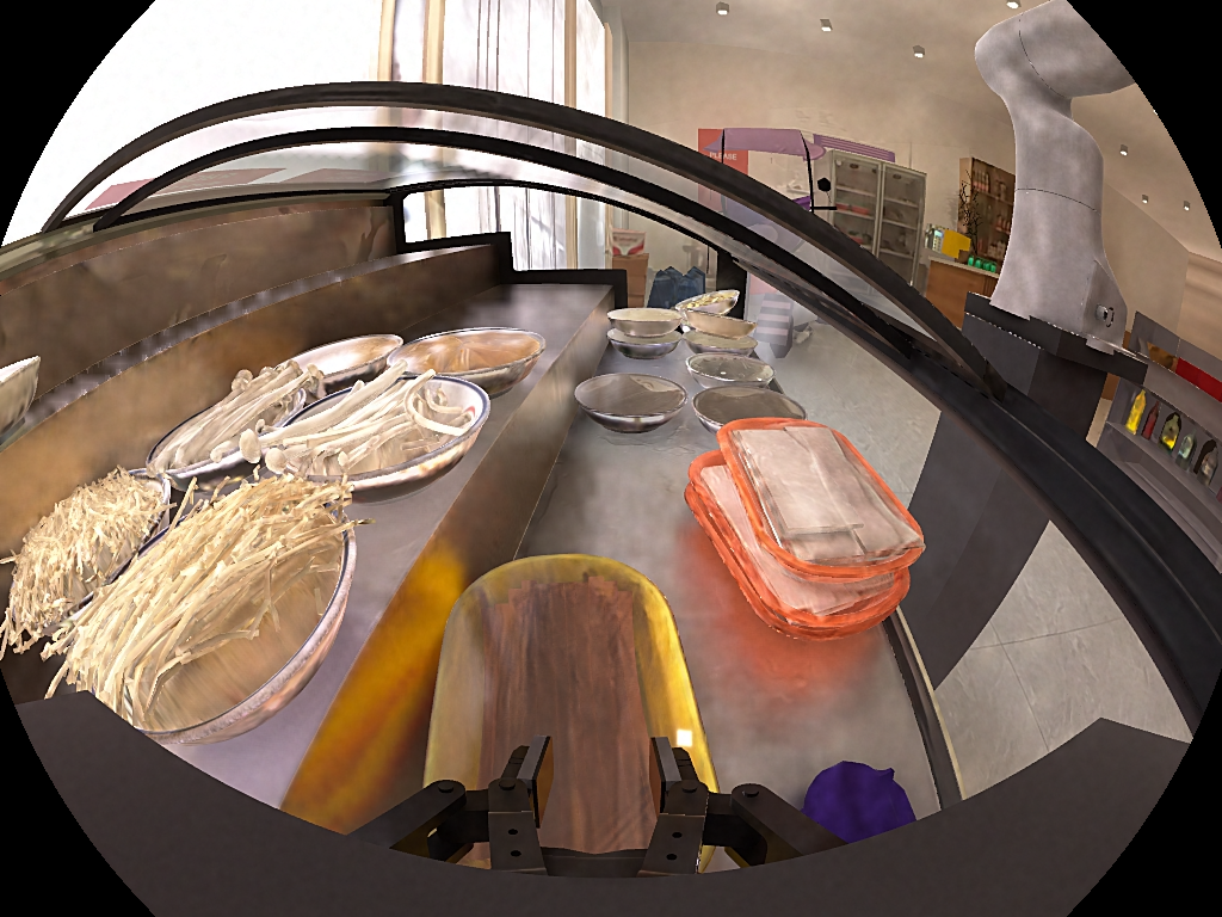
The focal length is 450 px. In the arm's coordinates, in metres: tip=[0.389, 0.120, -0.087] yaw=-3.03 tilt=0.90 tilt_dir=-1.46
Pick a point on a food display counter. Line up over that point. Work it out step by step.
Food display counter: pixel (592, 174)
Going straight down, the gripper lands at: (601, 772)
Error right in the image ≈ -0.006 m
Error up in the image ≈ 0.193 m
Image right, in the arm's axes = (cos(yaw), sin(yaw)) = (cos(-3.03), sin(-3.03)) = (-0.994, -0.111)
Image up, in the arm's axes = (-sin(yaw), cos(yaw)) = (0.111, -0.994)
Move = error right · image right + error up · image up = -0.006 · (-0.994, -0.111) + 0.193 · (0.111, -0.994) = (0.027, -0.191) m
New position = tip + move = (0.389, 0.120) + (0.027, -0.191) = (0.416, -0.071) m
Distance to move = √(0.027² + (-0.191)²) = 0.193 m
Lined up before the move (within 0.02 m)? 0.193 ≥ 0.02, so no
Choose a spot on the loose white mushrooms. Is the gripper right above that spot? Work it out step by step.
Loose white mushrooms: pixel (242, 407)
Going straight down, the gripper lands at: (601, 772)
Error right in the image ≈ -0.248 m
Error up in the image ≈ 0.151 m
Image right, in the arm's axes = (cos(yaw), sin(yaw)) = (cos(-3.03), sin(-3.03)) = (-0.994, -0.111)
Image up, in the arm's axes = (-sin(yaw), cos(yaw)) = (0.111, -0.994)
Move = error right · image right + error up · image up = -0.248 · (-0.994, -0.111) + 0.151 · (0.111, -0.994) = (0.263, -0.123) m
New position = tip + move = (0.389, 0.120) + (0.263, -0.123) = (0.652, -0.003) m
Distance to move = √(0.263² + (-0.123)²) = 0.290 m
Lined up (within 0.02 m)? 0.290 ≥ 0.02, so no
